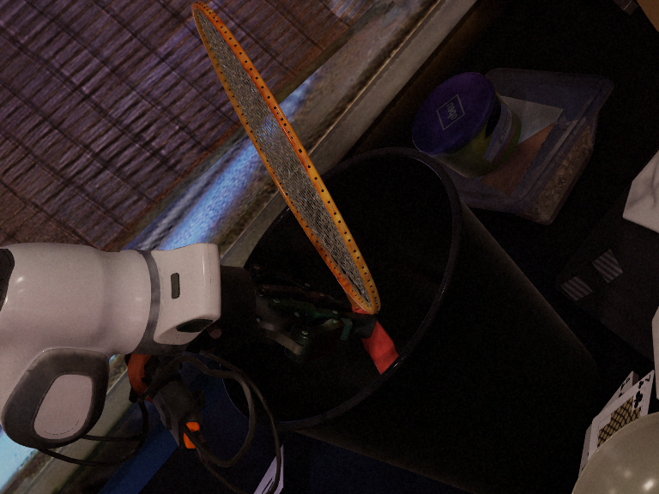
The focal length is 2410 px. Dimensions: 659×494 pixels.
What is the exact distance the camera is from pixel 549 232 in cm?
237.0

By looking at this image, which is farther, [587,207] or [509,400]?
[587,207]

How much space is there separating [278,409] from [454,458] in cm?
16.3

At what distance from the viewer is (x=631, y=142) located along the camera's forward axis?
2352 mm

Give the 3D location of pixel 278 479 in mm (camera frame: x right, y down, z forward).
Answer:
(-41, 189, 1955)

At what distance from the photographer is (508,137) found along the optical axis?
2.356m

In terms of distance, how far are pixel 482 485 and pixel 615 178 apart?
13.88 inches

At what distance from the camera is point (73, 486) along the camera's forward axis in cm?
329.2

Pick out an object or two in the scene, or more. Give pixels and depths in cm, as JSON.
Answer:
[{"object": "playing card", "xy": [631, 380], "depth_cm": 217.6}, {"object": "badminton racket", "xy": [321, 191], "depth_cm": 187.0}, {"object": "tub", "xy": [441, 125], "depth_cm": 236.2}, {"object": "clear plastic container", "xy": [578, 156], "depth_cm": 235.7}]

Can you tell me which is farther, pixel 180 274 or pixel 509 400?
pixel 509 400

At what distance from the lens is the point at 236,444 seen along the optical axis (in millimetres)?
2549

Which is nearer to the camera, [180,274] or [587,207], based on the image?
[180,274]

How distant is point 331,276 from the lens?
2242 millimetres

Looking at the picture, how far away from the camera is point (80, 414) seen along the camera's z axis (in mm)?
1995

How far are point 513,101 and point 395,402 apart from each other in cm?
48.5

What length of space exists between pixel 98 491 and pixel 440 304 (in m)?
1.410

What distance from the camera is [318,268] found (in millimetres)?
2236

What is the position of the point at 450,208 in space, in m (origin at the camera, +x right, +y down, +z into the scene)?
(0.108, -0.034, 2.168)
